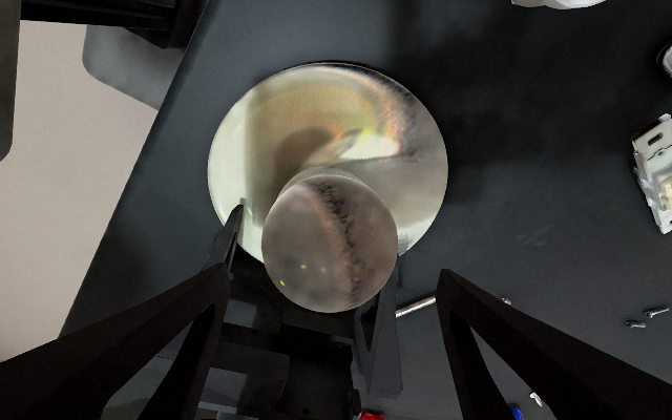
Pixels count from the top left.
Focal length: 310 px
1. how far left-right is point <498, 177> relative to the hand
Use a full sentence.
Centering the tool tip on point <498, 177> calls for a sideways translation of 10.3 cm to the right.
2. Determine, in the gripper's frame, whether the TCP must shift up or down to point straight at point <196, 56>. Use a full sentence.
In the gripper frame, pointing straight at point <196, 56> requires the gripper to move up.
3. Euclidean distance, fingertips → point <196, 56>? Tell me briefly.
Straight-line range from the fingertips to point <196, 56>: 13.8 cm.
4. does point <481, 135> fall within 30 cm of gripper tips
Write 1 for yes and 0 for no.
1
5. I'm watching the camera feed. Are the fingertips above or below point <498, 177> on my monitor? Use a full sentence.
In the image, the fingertips are below point <498, 177>.
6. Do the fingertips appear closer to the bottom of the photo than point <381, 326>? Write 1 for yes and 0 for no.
0.
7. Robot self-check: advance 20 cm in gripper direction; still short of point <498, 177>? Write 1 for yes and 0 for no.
0
